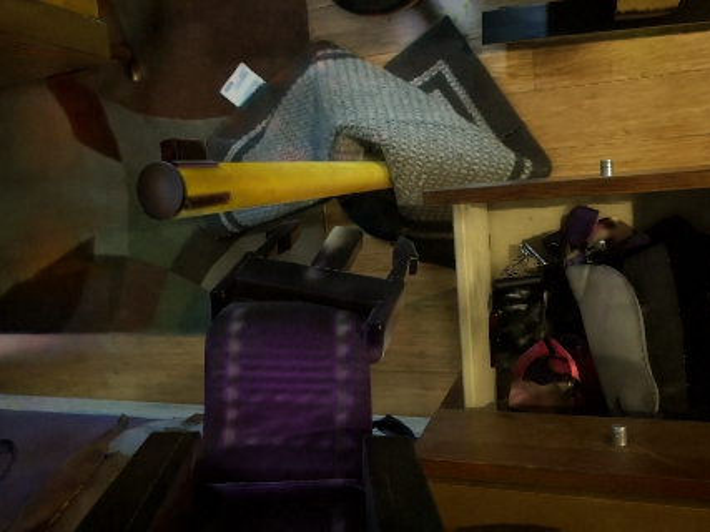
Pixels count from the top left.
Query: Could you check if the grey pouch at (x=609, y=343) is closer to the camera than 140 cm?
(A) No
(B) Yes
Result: (B) Yes
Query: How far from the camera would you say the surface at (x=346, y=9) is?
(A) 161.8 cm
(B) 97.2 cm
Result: (A) 161.8 cm
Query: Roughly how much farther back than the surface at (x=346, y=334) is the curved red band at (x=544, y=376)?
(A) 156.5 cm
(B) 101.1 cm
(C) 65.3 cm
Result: (C) 65.3 cm
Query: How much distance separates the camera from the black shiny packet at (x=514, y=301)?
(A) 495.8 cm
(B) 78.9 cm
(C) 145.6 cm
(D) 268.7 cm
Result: (B) 78.9 cm
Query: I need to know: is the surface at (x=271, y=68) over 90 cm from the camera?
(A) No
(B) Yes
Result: (B) Yes
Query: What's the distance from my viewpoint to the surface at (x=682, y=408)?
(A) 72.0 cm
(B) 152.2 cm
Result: (A) 72.0 cm
